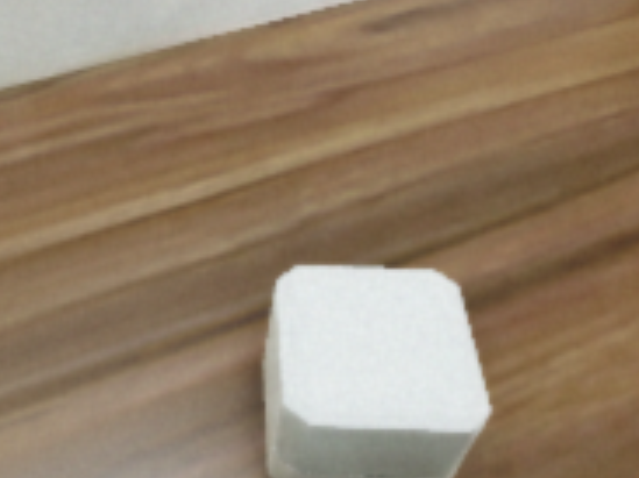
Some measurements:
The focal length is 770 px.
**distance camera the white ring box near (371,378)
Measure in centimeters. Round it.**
Looks like 19 cm.

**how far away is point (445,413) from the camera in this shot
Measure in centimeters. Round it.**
Estimated at 19 cm.

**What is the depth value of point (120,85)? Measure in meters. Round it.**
That's 0.33 m.

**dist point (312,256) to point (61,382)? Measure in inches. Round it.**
Roughly 4 in.

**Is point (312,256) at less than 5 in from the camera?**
No

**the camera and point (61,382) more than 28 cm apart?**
No

